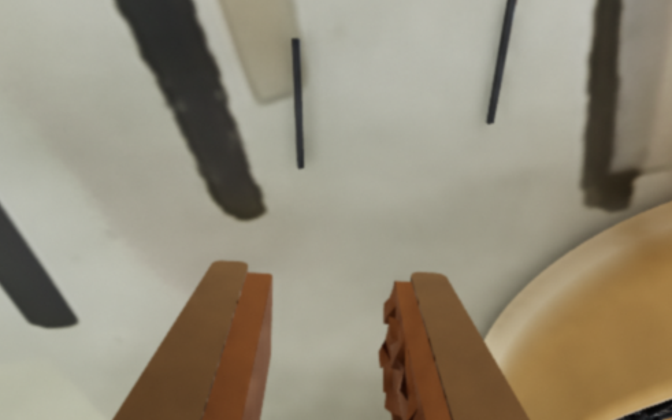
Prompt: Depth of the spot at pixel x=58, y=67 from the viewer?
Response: 4.2 inches

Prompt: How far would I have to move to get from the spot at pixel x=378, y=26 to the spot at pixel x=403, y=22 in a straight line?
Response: 0.2 inches

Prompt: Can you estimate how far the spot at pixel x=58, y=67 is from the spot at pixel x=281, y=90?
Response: 1.7 inches

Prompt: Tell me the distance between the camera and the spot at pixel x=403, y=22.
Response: 4.0 inches

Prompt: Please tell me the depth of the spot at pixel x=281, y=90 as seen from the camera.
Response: 4.3 inches

